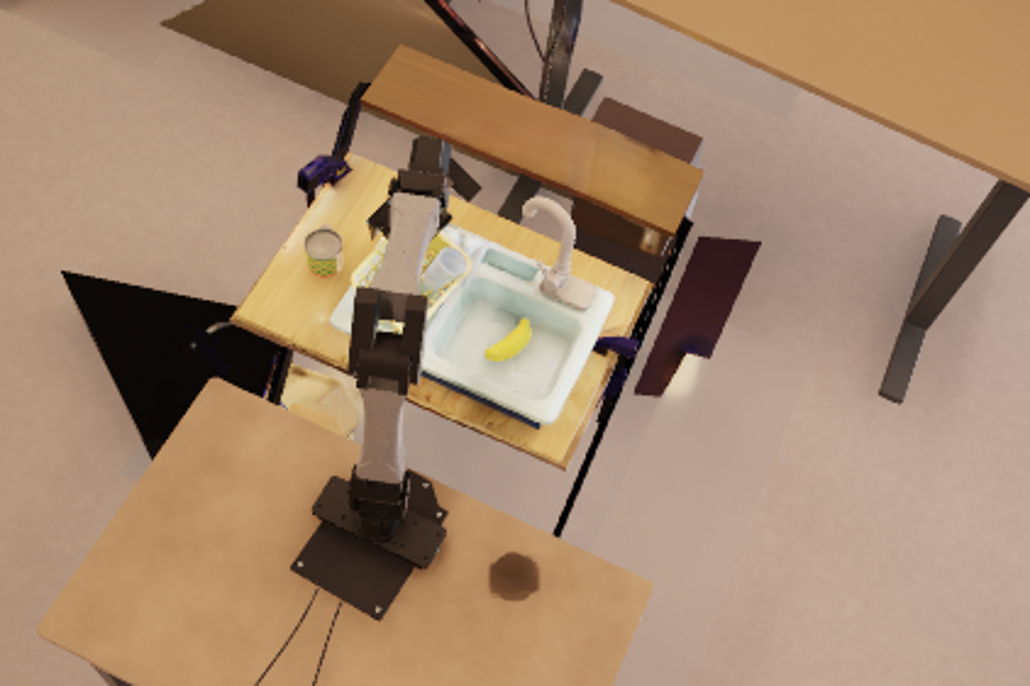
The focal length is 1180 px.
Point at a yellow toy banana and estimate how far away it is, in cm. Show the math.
Pixel: (499, 352)
Opposite edges: (491, 361), (529, 328)
Apparent span = √((529 − 491)² + (361 − 328)²) = 50 px
Physical span ≈ 8.2 cm
Distance = focal length × physical span / apparent span = 1180 × 8.2 / 50 = 193.5 cm
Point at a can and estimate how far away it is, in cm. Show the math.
Pixel: (323, 247)
Opposite edges: (322, 227), (322, 277)
Apparent span = 277 − 227 = 50 px
Physical span ≈ 8.4 cm
Distance = focal length × physical span / apparent span = 1180 × 8.4 / 50 = 198.2 cm
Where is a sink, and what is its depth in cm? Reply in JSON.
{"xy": [555, 325], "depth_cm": 191.8}
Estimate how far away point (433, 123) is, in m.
2.062
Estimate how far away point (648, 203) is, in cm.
201.6
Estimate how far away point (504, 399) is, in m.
1.800
